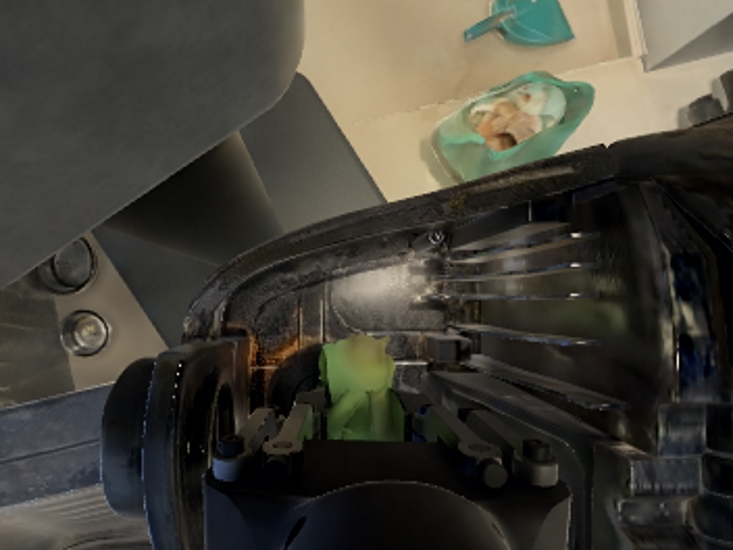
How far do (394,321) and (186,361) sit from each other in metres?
0.159

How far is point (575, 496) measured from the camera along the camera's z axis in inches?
7.54

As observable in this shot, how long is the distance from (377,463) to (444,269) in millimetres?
204

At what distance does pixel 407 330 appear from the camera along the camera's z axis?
12.10 inches

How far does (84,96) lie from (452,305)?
246 mm

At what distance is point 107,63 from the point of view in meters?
0.112

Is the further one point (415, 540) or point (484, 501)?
point (484, 501)

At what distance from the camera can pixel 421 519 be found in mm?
73

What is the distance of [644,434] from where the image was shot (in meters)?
0.159

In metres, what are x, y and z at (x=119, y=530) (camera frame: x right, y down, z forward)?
(-0.316, 0.326, 0.507)

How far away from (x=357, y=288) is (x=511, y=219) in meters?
0.113

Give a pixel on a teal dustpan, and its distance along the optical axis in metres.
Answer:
(519, 15), 1.370 metres

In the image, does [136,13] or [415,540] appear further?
[136,13]

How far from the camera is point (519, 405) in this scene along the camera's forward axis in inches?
8.55

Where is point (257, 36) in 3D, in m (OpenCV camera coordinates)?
(-0.036, -0.073, 0.145)

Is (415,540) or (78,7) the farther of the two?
(78,7)

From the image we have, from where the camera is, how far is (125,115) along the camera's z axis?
13.4 centimetres

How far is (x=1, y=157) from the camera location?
4.45 inches
